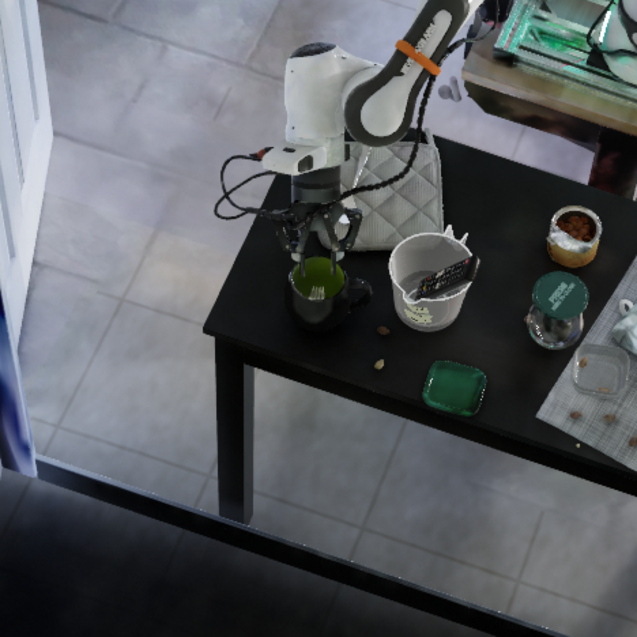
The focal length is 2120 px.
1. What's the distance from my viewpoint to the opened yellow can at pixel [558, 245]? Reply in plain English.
From where the picture was taken, the opened yellow can at pixel [558, 245] is about 3.47 m away.
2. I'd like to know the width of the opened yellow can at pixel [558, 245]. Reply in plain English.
The opened yellow can at pixel [558, 245] is approximately 0.08 m in width.
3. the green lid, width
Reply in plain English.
Edge to edge, the green lid spans 0.09 m.
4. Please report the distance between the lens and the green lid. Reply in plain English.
The camera sees the green lid at a depth of 3.34 m.
